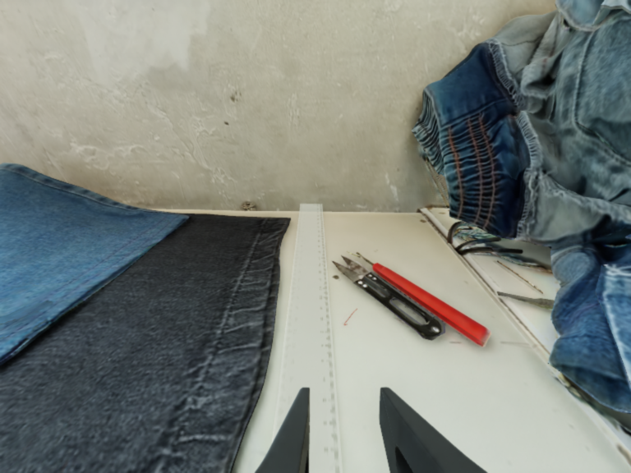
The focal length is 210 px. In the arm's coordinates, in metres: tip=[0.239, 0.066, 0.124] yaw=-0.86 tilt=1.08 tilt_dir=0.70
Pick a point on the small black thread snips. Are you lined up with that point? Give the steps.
Small black thread snips: at (356, 274)
Going straight down, the gripper lands at: (334, 439)
Error right in the picture ≈ 0.030 m
Error up in the picture ≈ 0.111 m
Picture right, in the arm's axes = (cos(yaw), sin(yaw)) = (cos(-0.86), sin(-0.86)) = (0.652, -0.758)
Picture up, in the arm's axes = (-sin(yaw), cos(yaw)) = (0.758, 0.652)
Move = error right * picture right + error up * picture up = 0.030 * (0.652, -0.758) + 0.111 * (0.758, 0.652) = (0.104, 0.050) m
Target = tip + move = (0.239, 0.066) + (0.104, 0.050) = (0.343, 0.116) m
Distance to move = sqrt(0.104^2 + 0.050^2) = 0.115 m
Lined up (within 0.02 m)? 0.115 >= 0.02, so no
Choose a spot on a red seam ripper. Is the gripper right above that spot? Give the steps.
Red seam ripper: at (428, 303)
Going straight down, the gripper lands at: (334, 439)
Error right in the picture ≈ 0.079 m
Error up in the picture ≈ 0.075 m
Picture right, in the arm's axes = (cos(yaw), sin(yaw)) = (cos(-0.86), sin(-0.86)) = (0.652, -0.758)
Picture up, in the arm's axes = (-sin(yaw), cos(yaw)) = (0.758, 0.652)
Move = error right * picture right + error up * picture up = 0.079 * (0.652, -0.758) + 0.075 * (0.758, 0.652) = (0.108, -0.011) m
Target = tip + move = (0.239, 0.066) + (0.108, -0.011) = (0.347, 0.055) m
Distance to move = sqrt(0.108^2 + (-0.011)^2) = 0.109 m
Lined up (within 0.02 m)? 0.109 >= 0.02, so no
